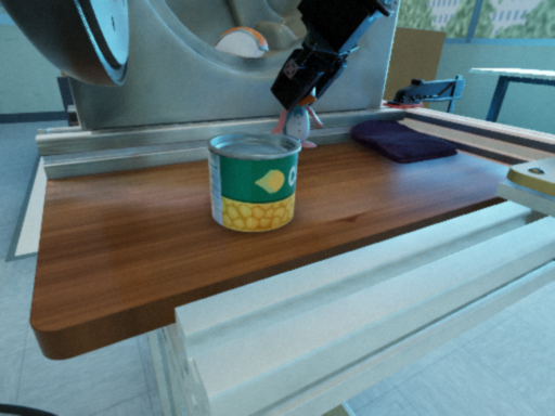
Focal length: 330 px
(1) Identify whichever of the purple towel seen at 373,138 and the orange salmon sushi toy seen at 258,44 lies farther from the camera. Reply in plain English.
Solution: Looks like the purple towel.
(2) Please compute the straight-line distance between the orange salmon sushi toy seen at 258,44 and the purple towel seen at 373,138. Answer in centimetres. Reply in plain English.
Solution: Estimated: 17.8 cm.
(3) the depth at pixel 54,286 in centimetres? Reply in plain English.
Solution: The camera is 17.2 cm from pixel 54,286.
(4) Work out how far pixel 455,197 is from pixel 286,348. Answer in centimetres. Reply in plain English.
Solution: Best guess: 25.9 cm.
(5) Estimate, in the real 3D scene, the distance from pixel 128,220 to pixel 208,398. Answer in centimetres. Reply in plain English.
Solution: Roughly 18.4 cm in a straight line.
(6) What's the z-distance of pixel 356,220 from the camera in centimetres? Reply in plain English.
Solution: Its depth is about 25.0 cm.
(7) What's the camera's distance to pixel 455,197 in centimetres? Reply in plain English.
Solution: 29.6 cm.
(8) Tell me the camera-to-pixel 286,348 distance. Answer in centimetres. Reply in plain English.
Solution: About 9.7 cm from the camera.
